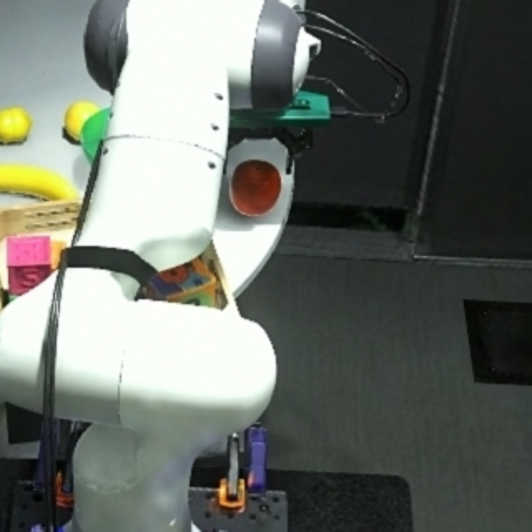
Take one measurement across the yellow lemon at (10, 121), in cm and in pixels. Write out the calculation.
True size ≈ 4.6 cm
Edge pixels: (9, 109), (13, 141)
Size in pixels = √((13 − 9)² + (141 − 109)²) = 32 px
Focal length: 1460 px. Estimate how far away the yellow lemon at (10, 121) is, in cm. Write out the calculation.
Depth = focal length × true size ÷ size in pixels = 1460 × 4.6 ÷ 32 = 209.9 cm
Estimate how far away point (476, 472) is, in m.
2.70
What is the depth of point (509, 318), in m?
3.01
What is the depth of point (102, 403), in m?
1.24
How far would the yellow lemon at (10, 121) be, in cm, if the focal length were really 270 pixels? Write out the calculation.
Depth = focal length × true size ÷ size in pixels = 270 × 4.6 ÷ 32 = 38.8 cm
